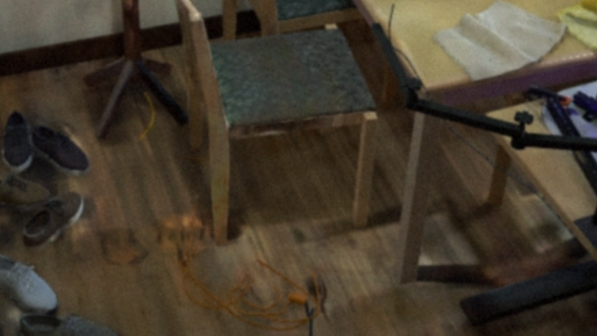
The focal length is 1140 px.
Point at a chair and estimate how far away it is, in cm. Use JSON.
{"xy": [263, 98], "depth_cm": 327.2}
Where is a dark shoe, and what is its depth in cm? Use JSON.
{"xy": [42, 226], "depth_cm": 351.7}
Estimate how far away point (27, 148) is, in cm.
377.3
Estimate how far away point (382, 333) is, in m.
3.191
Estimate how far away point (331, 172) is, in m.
3.707
